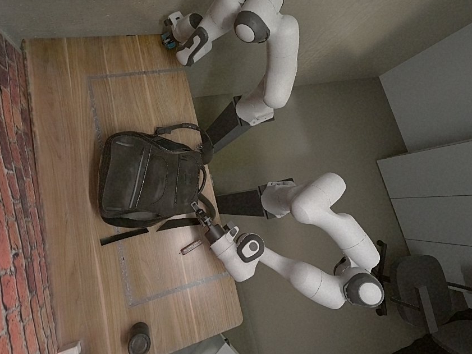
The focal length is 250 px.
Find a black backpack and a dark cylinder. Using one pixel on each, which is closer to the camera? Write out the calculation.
Black backpack: pixel (148, 194), depth ≈ 102.0 cm
Dark cylinder: pixel (136, 345), depth ≈ 91.7 cm
Compare the depths: 91.7 < 102.0
Answer: dark cylinder
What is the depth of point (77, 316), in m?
0.976
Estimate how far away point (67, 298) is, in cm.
98.0
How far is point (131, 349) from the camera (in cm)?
91.1
